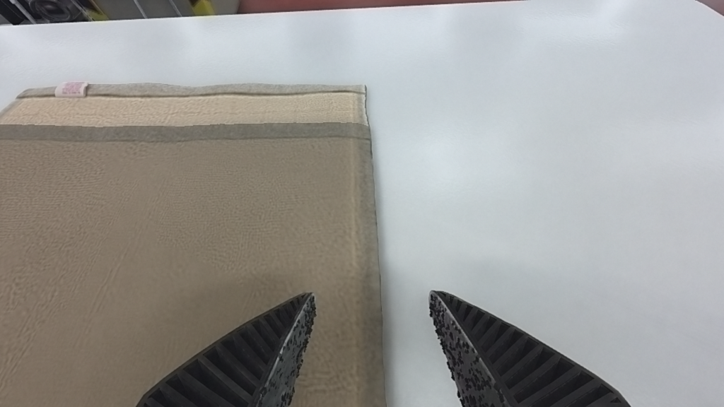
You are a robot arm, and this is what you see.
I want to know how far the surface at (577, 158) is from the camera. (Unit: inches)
7.4 inches

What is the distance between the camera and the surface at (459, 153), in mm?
192 millimetres

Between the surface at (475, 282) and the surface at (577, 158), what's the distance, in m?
0.139 metres

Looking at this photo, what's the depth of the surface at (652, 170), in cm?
18.3 centimetres

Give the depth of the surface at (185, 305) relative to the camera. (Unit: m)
0.131 metres

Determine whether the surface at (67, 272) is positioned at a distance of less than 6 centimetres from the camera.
No

